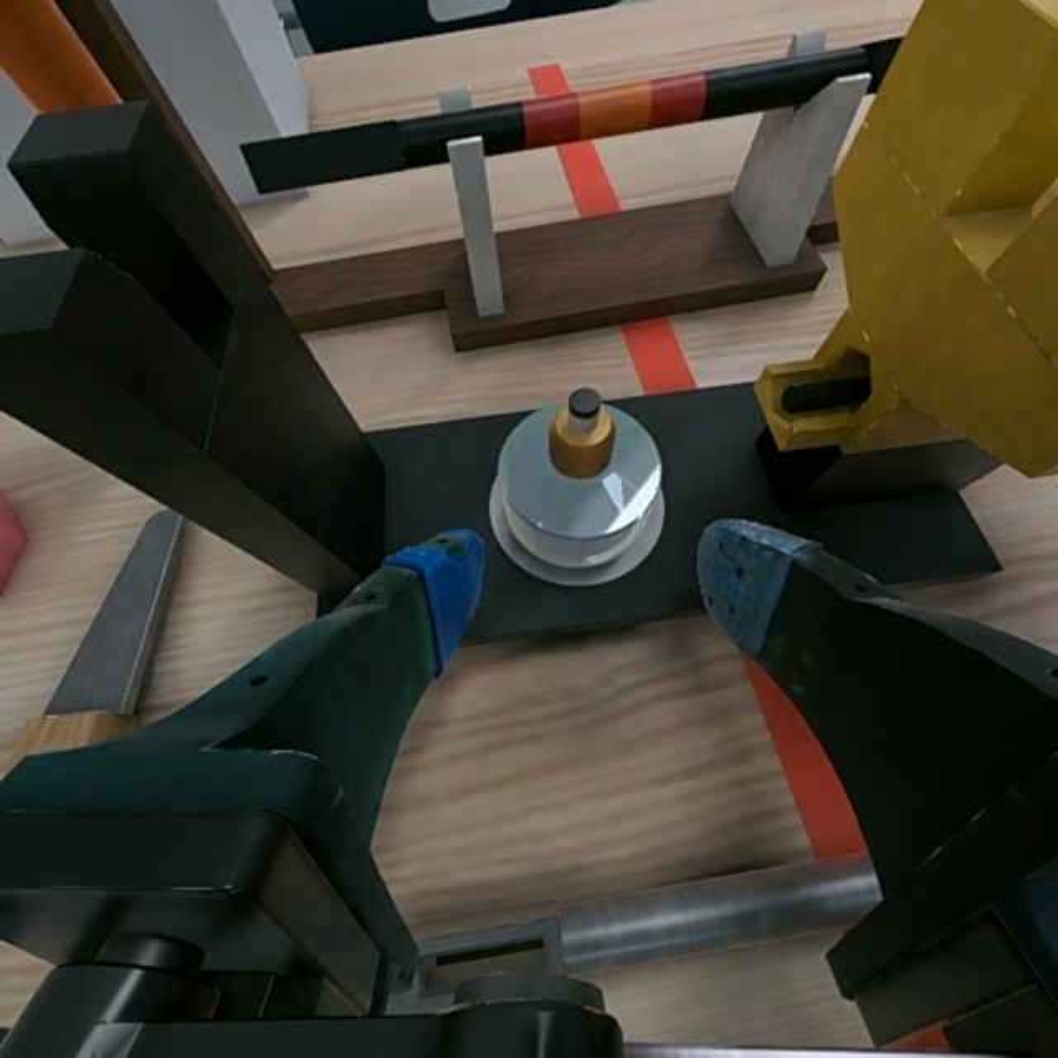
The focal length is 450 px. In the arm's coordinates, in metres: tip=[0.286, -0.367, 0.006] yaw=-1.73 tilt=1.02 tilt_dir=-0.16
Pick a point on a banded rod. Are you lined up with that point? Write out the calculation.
Banded rod: at (266, 171)
Going straight down, the gripper lands at: (584, 545)
Error right in the image ≈ -0.092 m
Error up in the image ≈ 0.105 m
Image right, in the arm's axes = (cos(yaw), sin(yaw)) = (cos(-1.73), sin(-1.73)) = (-0.159, -0.987)
Image up, in the arm's axes = (-sin(yaw), cos(yaw)) = (0.987, -0.159)
Move = error right × image right + error up × image up = -0.092 × (-0.159, -0.987) + 0.105 × (0.987, -0.159) = (0.118, 0.074) m
New position = tip + move = (0.286, -0.367) + (0.118, 0.074) = (0.404, -0.293) m
Distance to move = √(0.118² + 0.074²) = 0.139 m
Lined up (within 0.02 m)? 0.139 ≥ 0.02, so no
